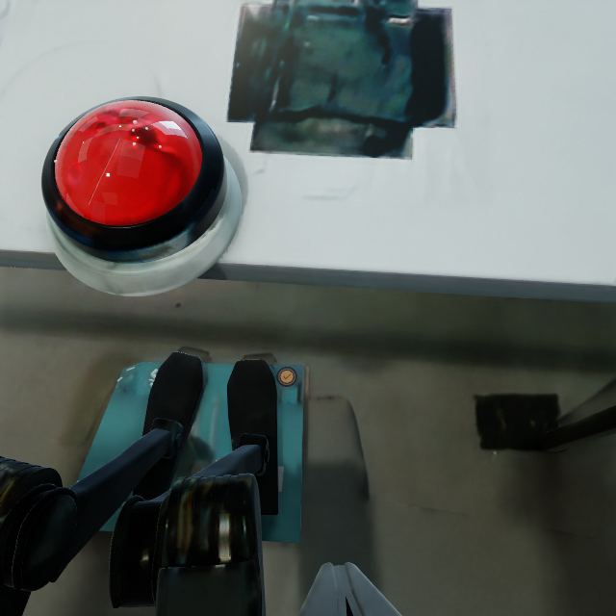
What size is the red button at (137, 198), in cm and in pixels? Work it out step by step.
Actual size ≈ 10.6 cm
Endpoints: (92, 107), (181, 286)
Apparent size = √((181 − 92)² + (286 − 107)²) = 200 px
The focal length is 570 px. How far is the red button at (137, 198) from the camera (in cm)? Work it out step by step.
Depth = focal length × actual size / apparent size = 570 × 10.6 / 200 = 30.2 cm
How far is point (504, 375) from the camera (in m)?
1.074
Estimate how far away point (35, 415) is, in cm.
105.0
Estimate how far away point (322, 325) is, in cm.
111.1
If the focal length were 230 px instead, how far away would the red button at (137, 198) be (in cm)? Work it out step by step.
Depth = focal length × actual size / apparent size = 230 × 10.6 / 200 = 12.2 cm
